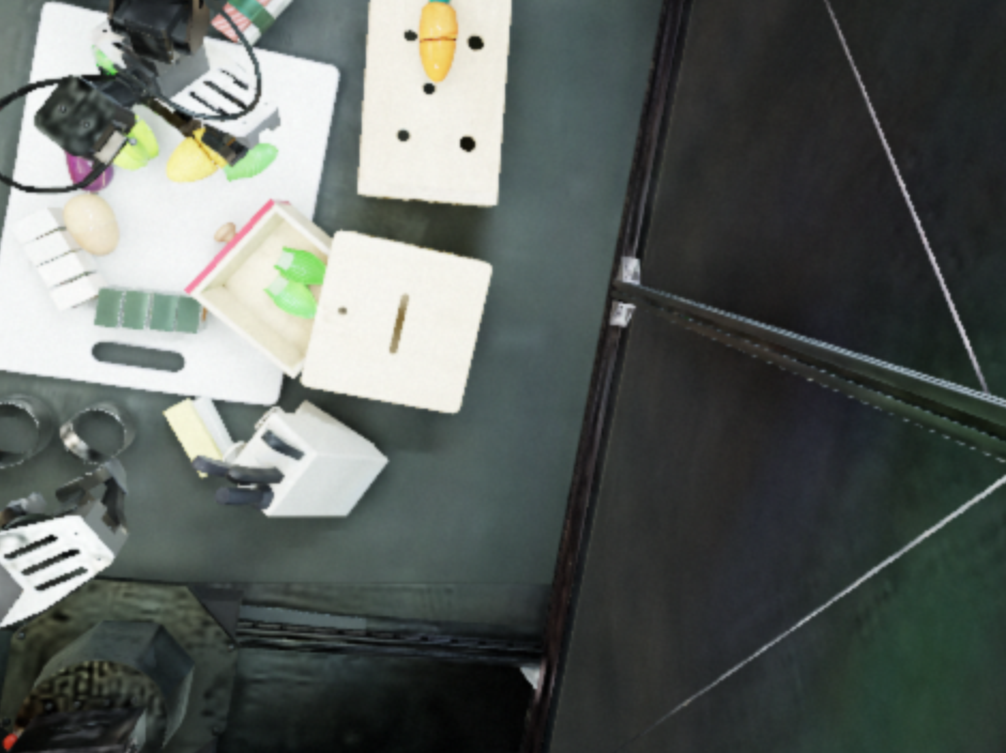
(1) Is the wooden drawer box seen at <362, 332> more than 9.5 cm in width?
(a) Yes
(b) No
Solution: a
(2) From the camera, how far is the wooden box seen at <397, 9>?
(a) 74.6 cm
(b) 322.7 cm
(c) 155.1 cm
Solution: a
